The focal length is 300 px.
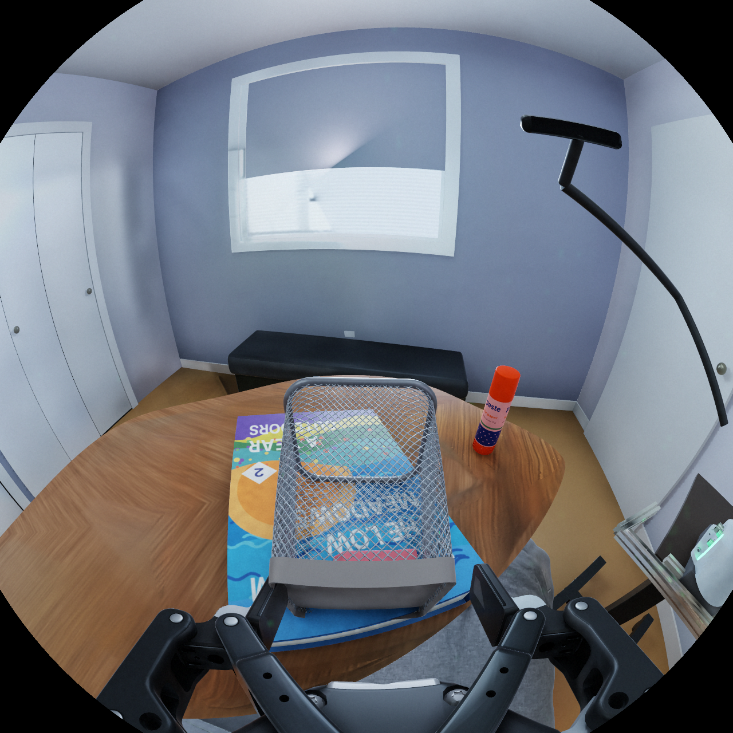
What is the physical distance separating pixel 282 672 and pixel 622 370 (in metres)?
1.982

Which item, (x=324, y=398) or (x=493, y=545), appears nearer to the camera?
(x=493, y=545)

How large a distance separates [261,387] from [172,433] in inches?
6.04

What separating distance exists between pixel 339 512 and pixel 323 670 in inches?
4.86

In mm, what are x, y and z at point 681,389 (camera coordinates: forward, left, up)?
(794, -1436, -103)

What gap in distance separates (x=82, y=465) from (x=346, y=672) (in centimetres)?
37.7

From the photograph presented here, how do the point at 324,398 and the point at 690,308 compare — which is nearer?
the point at 324,398

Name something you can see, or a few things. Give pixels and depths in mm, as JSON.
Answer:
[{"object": "glue stick", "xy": [501, 406], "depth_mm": 281}, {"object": "mesh pencil holder", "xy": [376, 582], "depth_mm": 89}]

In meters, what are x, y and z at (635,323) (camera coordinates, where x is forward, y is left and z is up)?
(1.175, -1.526, 0.245)

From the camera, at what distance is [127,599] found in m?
0.129

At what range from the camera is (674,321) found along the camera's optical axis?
0.853m

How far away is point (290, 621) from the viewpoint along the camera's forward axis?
4.69 inches

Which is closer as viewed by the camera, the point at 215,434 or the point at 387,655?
the point at 387,655

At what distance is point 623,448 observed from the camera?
46.58 inches

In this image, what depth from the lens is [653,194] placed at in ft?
2.801

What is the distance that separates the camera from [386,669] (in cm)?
36.2

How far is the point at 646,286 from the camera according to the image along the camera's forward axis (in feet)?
3.472

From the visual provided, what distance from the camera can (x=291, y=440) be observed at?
7.74 inches
